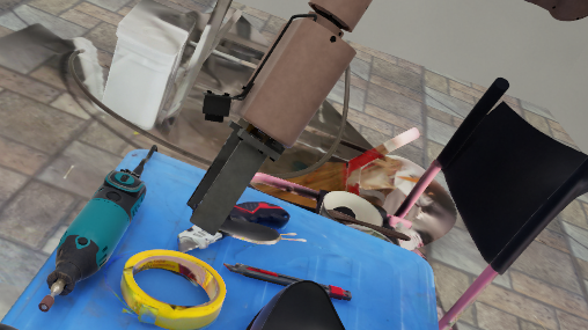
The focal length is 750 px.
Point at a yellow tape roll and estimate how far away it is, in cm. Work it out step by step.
Position in the image: (197, 319)
Endpoints: (121, 276), (222, 303)
Apparent size = sqrt((222 - 121)^2 + (303 - 276)^2) = 105 px
Real size ≈ 9.8 cm
Distance = focal length * real size / apparent size = 750 * 9.8 / 105 = 70.0 cm
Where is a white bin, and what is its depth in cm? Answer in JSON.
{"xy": [132, 74], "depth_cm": 206.3}
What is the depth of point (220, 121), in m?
0.675
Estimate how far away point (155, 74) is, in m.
2.052
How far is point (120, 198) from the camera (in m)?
0.762
